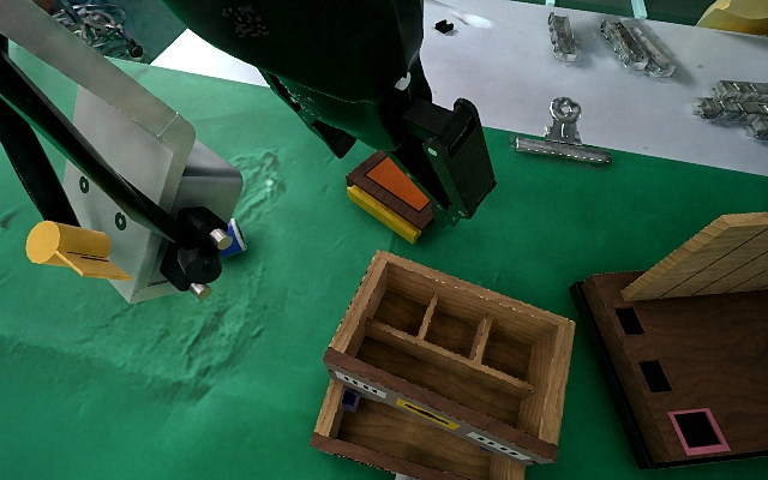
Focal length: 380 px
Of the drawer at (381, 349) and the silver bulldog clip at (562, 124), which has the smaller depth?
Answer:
the drawer
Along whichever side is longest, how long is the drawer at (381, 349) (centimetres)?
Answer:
approximately 9.0 centimetres
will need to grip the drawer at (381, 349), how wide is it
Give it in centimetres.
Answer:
approximately 6.1 centimetres
